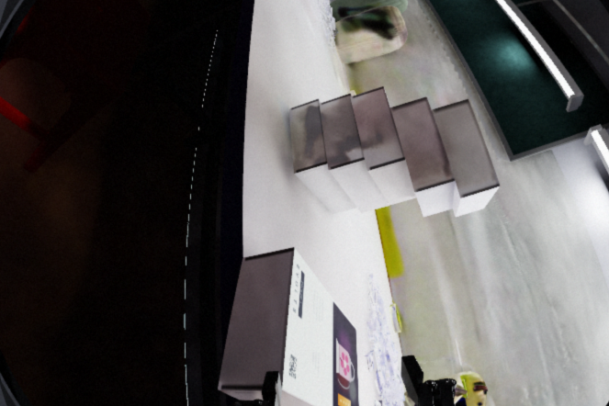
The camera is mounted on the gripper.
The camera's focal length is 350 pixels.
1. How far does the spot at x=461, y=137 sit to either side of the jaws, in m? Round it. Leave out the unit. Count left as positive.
-0.16
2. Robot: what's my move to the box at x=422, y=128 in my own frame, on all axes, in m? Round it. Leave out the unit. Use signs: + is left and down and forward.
[-0.12, -0.15, +0.25]
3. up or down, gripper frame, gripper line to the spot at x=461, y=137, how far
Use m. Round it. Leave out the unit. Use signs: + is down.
-0.14
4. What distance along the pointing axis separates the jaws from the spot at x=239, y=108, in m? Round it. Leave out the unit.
0.23
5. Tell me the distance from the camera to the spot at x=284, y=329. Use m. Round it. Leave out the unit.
0.21
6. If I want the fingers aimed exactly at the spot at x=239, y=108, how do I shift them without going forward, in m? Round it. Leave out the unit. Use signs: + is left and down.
[+0.10, -0.17]
